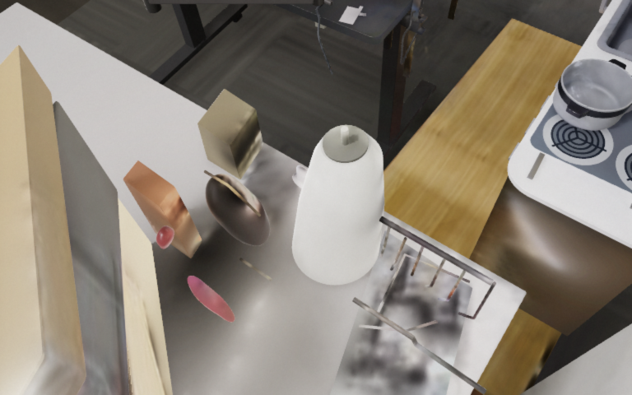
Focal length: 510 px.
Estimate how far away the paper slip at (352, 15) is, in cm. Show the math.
Physical size: about 5.5 cm
Edge pixels: (342, 15), (366, 15)
Size in pixels = 366 - 342 = 24 px
Depth = focal length * physical size / size in pixels = 510 * 5.5 / 24 = 116.9 cm
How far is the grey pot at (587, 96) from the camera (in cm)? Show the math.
Physical size: about 13.4 cm
Edge pixels: (592, 58), (592, 130)
Size in pixels = 130 - 58 = 72 px
Depth = focal length * physical size / size in pixels = 510 * 13.4 / 72 = 94.9 cm
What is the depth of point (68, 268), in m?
0.299
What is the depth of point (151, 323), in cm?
50.8
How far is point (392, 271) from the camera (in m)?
0.566
